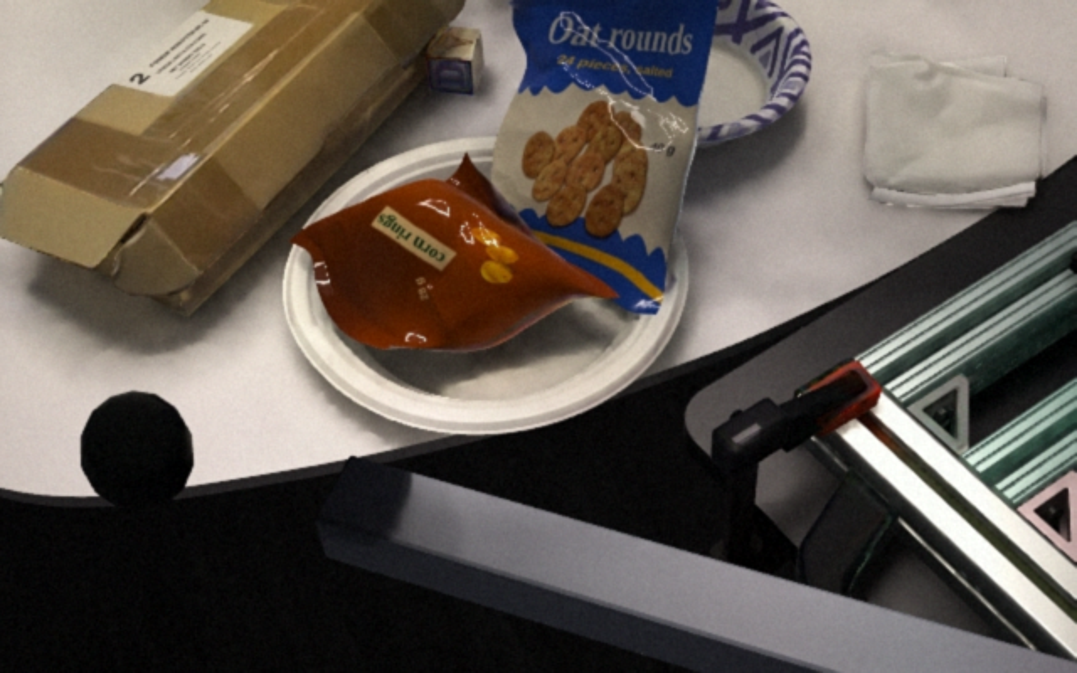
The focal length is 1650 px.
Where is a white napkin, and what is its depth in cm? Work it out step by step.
Location: (966, 116)
Edges: (867, 125), (1046, 134)
Size in pixels = √((1046 - 867)² + (134 - 125)²) = 179 px
True size ≈ 10.9 cm
Depth = focal length × true size / size in pixels = 1650 × 10.9 / 179 = 100.5 cm
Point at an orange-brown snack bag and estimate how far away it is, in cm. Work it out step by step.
Location: (409, 266)
Edges: (415, 181), (490, 346)
Size in pixels = √((490 - 415)² + (346 - 181)²) = 181 px
True size ≈ 9.9 cm
Depth = focal length × true size / size in pixels = 1650 × 9.9 / 181 = 90.2 cm
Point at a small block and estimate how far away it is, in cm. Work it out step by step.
Location: (460, 64)
Edges: (451, 92), (458, 27)
Size in pixels = √((458 - 451)² + (92 - 27)²) = 65 px
True size ≈ 4.1 cm
Depth = focal length × true size / size in pixels = 1650 × 4.1 / 65 = 104.1 cm
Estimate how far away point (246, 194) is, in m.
0.92
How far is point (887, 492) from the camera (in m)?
0.80
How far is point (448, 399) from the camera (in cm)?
86.7
